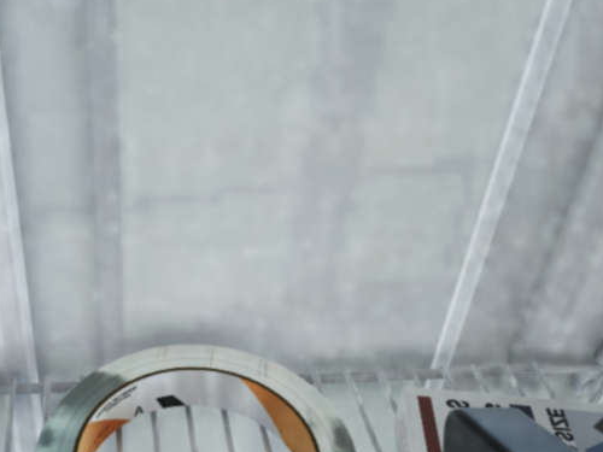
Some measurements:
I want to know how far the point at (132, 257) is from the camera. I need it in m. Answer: 0.278 meters
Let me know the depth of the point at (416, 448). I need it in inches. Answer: 10.4 inches
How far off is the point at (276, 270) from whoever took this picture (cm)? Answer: 29.5 centimeters
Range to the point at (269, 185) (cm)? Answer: 27.2 centimeters
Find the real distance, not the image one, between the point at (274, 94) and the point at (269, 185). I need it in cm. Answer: 3.4 centimeters
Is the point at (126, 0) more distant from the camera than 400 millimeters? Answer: Nope
